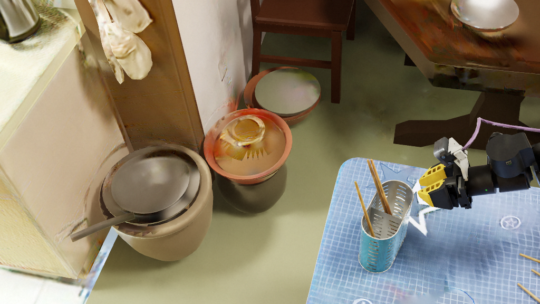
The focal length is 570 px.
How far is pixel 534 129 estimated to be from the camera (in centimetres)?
106.6

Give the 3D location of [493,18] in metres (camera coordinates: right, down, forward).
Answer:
(0.674, -0.402, 1.710)

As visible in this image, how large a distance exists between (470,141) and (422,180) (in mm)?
159

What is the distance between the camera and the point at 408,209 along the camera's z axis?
1.161m

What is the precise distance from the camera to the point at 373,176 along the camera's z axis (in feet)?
3.802

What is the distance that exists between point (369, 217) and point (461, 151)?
0.928 feet

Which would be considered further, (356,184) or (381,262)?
(381,262)

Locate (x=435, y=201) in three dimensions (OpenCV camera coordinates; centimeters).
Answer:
(32.1, 9.6, 109.8)

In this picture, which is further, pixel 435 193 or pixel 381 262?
pixel 381 262

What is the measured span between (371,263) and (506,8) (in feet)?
3.265

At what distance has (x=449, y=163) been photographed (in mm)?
1047

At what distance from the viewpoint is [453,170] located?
1.087 meters

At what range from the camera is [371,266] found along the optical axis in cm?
121.5

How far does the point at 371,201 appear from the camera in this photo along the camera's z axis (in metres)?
1.181

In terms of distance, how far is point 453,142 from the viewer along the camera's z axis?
1.068 metres

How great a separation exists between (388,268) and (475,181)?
291 millimetres

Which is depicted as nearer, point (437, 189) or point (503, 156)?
point (503, 156)
